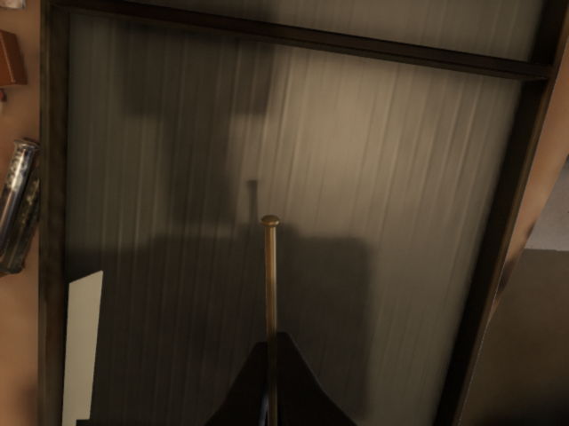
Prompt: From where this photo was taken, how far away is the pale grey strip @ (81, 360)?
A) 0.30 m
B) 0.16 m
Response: B) 0.16 m

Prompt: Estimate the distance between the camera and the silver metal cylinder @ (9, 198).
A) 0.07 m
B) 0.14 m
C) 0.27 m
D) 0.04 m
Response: B) 0.14 m

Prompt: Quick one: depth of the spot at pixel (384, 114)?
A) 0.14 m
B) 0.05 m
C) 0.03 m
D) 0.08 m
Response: A) 0.14 m

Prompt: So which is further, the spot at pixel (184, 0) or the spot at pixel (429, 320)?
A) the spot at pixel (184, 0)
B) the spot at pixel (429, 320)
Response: B) the spot at pixel (429, 320)

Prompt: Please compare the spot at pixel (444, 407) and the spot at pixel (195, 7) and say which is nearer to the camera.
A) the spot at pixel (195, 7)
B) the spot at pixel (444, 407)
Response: A) the spot at pixel (195, 7)

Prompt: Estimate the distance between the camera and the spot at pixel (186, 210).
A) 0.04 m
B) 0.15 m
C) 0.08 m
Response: B) 0.15 m

